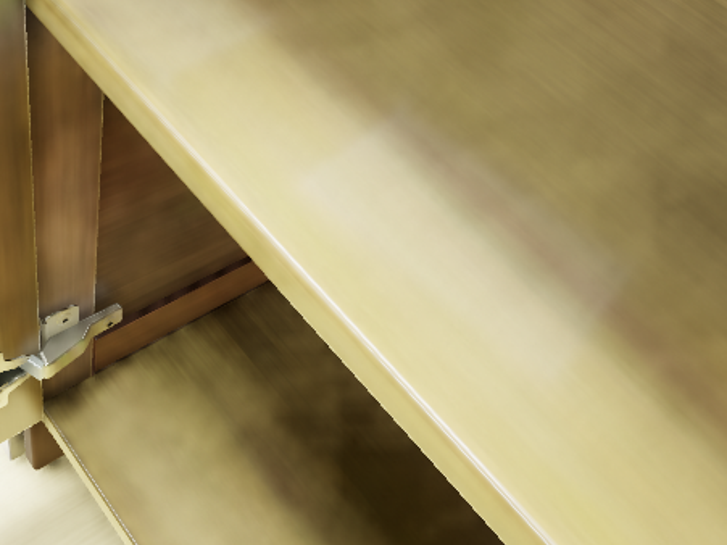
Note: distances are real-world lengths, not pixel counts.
The point at [595, 168] and the point at [387, 124] sit about 0.066 meters from each other.
The distance between the camera and the point at [232, 124] comes out to 0.220 meters.
The camera depth at the point at [387, 124] is 0.239 meters.
